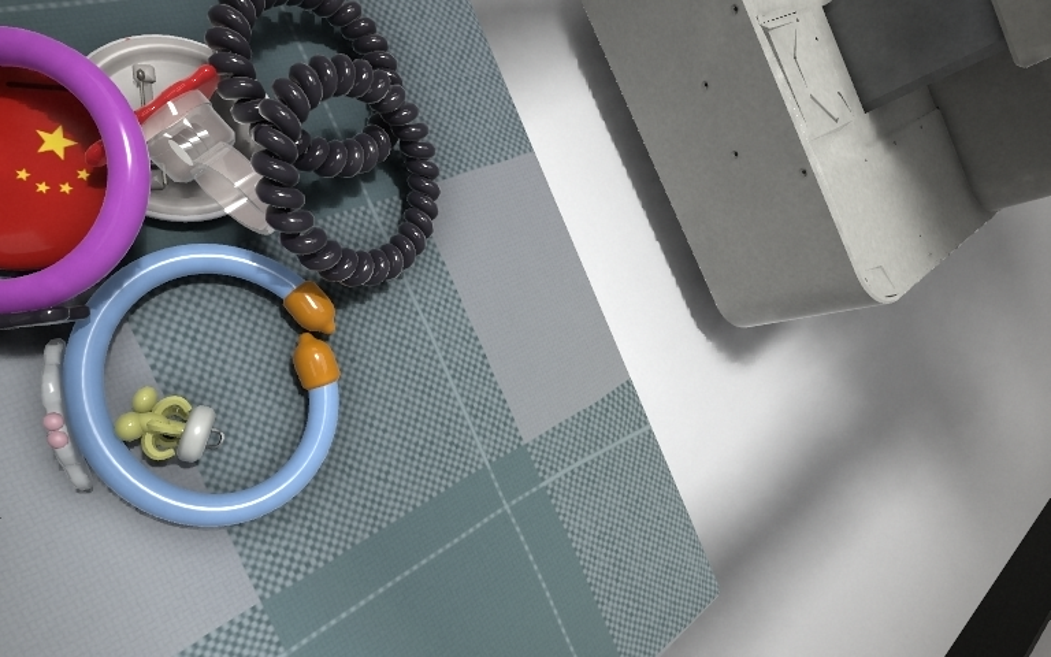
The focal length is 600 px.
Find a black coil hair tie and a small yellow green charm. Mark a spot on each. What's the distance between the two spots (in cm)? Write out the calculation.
Black coil hair tie: at (320, 80), depth ≈ 12.2 cm
Small yellow green charm: at (196, 438), depth ≈ 12.1 cm
Difference in the image plane ≈ 7.7 cm
Depth difference = 12.2 - 12.1 = 0.1 cm
Total distance = √(difference in the image plane² + depth difference²) = √(7.7² + 0.1²) = 7.7 cm
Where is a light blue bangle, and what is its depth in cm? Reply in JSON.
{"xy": [67, 396], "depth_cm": 11.6}
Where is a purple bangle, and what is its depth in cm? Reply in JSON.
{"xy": [122, 205], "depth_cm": 10.7}
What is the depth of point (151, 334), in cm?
13.0
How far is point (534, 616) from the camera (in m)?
0.165
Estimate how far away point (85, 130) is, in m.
0.120
